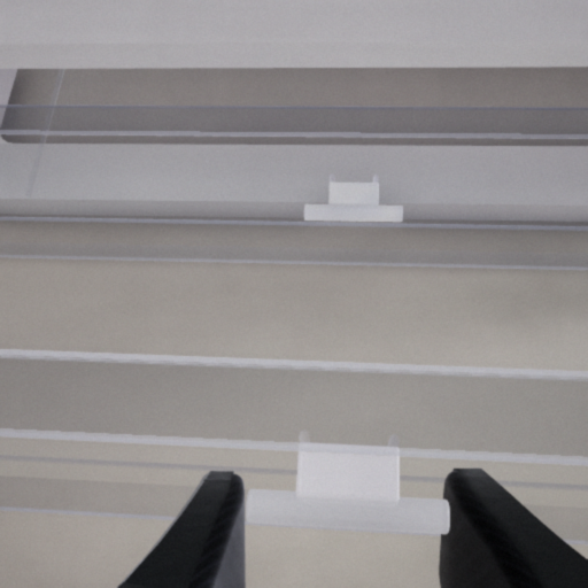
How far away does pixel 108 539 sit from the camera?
0.677 feet

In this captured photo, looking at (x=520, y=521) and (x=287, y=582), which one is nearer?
(x=520, y=521)

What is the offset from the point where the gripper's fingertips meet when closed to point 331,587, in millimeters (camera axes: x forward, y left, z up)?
(88, -3, -47)

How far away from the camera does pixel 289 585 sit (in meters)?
0.198

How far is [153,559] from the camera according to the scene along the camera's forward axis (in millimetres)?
80

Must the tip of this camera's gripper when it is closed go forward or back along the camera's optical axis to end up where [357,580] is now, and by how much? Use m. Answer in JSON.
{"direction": "forward", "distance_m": 0.088}

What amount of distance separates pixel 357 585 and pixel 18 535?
0.100 meters

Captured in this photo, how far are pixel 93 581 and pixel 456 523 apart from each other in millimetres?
141

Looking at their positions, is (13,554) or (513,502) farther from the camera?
(13,554)

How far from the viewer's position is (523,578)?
0.249ft

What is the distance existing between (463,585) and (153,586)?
4.4 cm

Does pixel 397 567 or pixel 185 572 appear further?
pixel 397 567

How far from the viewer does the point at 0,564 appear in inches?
8.07

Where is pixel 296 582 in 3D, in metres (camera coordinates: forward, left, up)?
(0.198, -0.001, -0.081)

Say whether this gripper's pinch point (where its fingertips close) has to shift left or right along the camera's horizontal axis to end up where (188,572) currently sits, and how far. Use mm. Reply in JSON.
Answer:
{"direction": "left", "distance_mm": 19}

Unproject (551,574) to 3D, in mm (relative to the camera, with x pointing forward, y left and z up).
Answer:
(76, -28, -30)

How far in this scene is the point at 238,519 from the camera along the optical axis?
0.309ft

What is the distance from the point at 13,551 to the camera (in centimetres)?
20.6

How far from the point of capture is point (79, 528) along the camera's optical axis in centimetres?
20.8

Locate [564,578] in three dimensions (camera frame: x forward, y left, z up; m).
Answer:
(0.075, -0.029, -0.030)

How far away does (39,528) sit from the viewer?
209mm

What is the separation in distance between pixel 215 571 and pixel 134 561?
13.7cm

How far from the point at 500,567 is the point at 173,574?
37 mm

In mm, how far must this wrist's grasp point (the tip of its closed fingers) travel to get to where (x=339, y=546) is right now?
100
